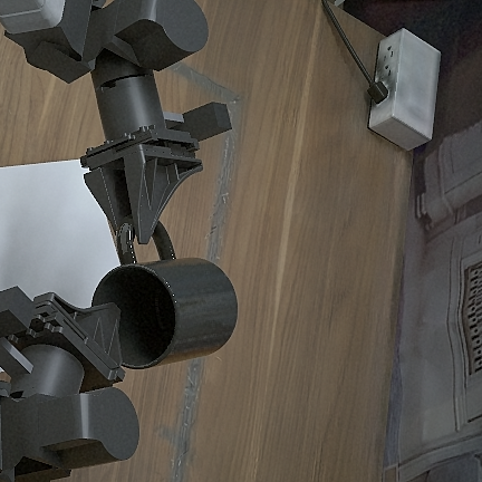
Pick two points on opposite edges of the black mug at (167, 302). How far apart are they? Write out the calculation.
Real span ≈ 13.3 cm
Endpoints: (101, 279), (235, 327)
Span in pixels = √((235 − 101)² + (327 − 279)²) = 142 px
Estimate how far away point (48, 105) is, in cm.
172.9
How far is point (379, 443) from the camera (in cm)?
183.2
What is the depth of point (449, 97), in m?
2.011
